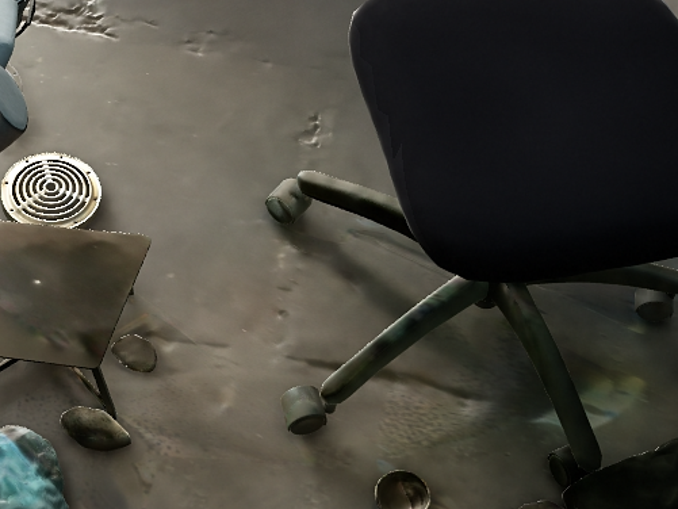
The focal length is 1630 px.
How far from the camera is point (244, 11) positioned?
105.79 inches

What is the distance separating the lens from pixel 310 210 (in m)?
2.461

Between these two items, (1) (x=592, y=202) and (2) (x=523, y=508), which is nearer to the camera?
(1) (x=592, y=202)

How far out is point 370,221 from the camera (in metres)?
2.460

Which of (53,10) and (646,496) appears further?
(53,10)

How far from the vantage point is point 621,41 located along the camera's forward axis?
2.074 m

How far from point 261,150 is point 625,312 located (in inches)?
23.93

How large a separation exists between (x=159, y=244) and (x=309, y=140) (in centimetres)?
31.6

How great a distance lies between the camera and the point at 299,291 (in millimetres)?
2374

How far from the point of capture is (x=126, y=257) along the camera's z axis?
2154mm

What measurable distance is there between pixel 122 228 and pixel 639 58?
31.65 inches

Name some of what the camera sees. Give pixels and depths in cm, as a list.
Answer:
- swivel chair (642, 142): 197.6 cm
- round metal grille (84, 218): 237.6 cm
- loose stone (133, 355): 226.5 cm
- small round hollow bowl (403, 489): 219.3 cm

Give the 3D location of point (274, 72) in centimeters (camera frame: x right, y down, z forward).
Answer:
(-10.4, -29.3, 261.6)

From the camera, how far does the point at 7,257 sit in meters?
2.130

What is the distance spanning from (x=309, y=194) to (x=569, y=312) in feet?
1.390

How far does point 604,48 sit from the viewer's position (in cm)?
206.2

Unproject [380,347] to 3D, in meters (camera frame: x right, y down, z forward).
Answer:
(0.057, 0.125, 2.191)
